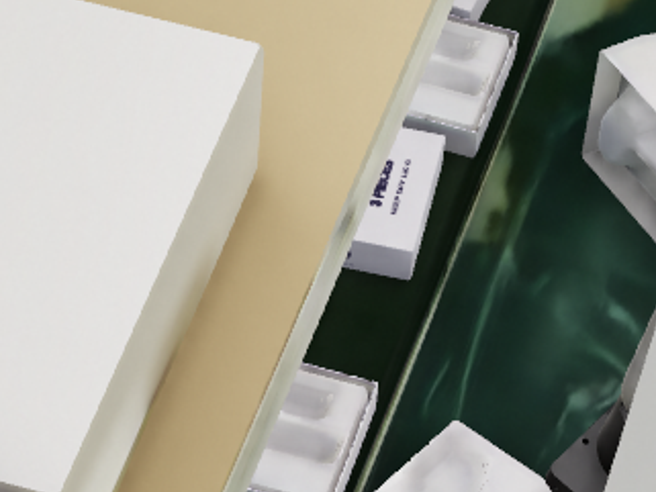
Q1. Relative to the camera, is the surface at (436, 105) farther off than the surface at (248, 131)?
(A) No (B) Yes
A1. (B)

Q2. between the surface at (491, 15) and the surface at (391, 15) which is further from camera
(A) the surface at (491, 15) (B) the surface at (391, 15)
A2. (A)

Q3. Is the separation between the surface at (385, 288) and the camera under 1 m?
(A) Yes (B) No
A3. (B)

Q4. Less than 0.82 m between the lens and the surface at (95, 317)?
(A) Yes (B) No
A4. (B)

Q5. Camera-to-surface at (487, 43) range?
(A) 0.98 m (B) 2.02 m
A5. (B)

